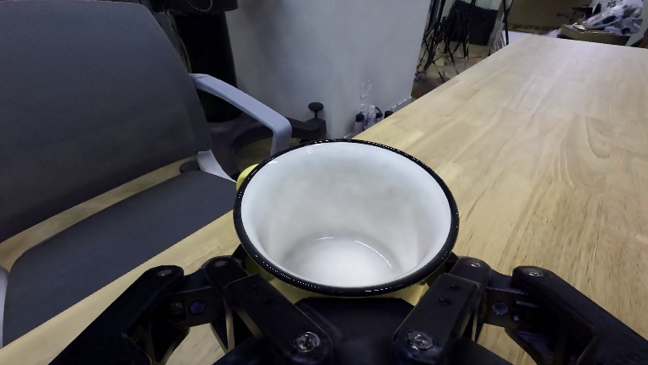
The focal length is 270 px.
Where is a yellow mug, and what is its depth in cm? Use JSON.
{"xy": [360, 215], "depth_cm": 18.2}
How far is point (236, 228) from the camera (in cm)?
10.4
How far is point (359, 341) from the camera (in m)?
0.07
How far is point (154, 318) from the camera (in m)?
0.10
